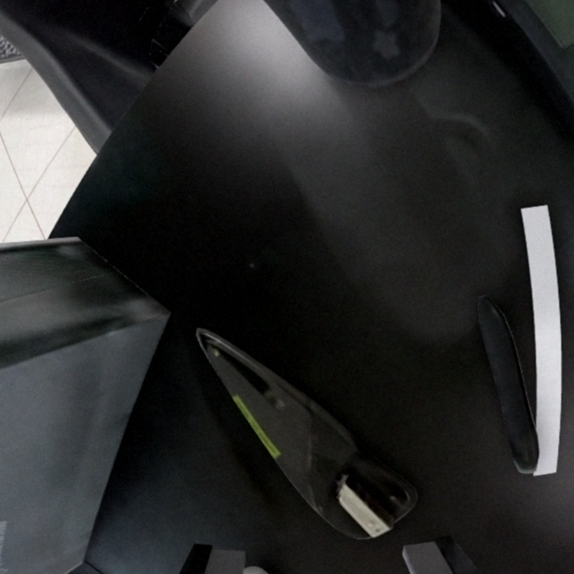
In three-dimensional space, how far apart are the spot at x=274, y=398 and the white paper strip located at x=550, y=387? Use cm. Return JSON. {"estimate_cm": 14.5}
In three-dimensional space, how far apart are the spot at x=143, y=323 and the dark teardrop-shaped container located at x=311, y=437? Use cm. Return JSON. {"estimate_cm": 11.1}
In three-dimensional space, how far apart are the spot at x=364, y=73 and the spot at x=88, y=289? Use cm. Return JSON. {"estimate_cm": 18.3}
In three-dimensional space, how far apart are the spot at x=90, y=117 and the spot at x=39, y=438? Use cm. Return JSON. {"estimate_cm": 39.0}
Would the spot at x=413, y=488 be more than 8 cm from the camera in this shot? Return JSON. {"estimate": true}
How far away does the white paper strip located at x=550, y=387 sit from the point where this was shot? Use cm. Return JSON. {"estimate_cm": 16.6}
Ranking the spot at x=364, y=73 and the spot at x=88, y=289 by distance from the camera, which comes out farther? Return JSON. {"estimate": "spot at x=88, y=289"}
